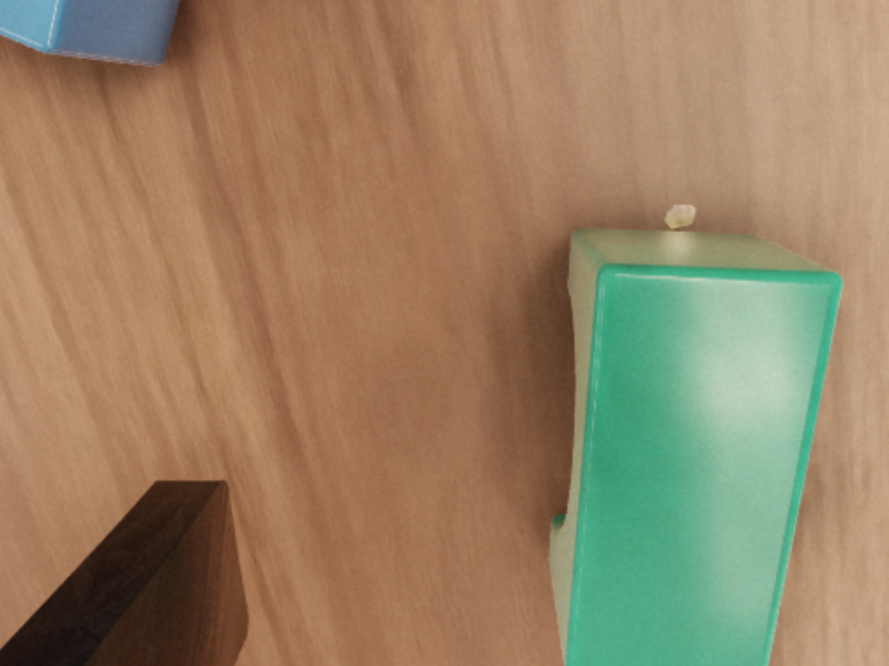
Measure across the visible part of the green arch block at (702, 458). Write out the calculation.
True span ≈ 2.9 cm
Opposite edges: (572, 449), (807, 466)
Span in pixels = √((807 - 572)² + (466 - 449)²) = 236 px
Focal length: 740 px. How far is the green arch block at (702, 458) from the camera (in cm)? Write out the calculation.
Distance = focal length × true span / span in pixels = 740 × 2.9 / 236 = 9.1 cm
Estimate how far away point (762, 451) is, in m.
0.093
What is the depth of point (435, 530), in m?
0.131
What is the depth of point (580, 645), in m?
0.102
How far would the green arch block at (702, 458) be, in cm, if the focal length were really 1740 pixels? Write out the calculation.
Distance = focal length × true span / span in pixels = 1740 × 2.9 / 236 = 21.4 cm
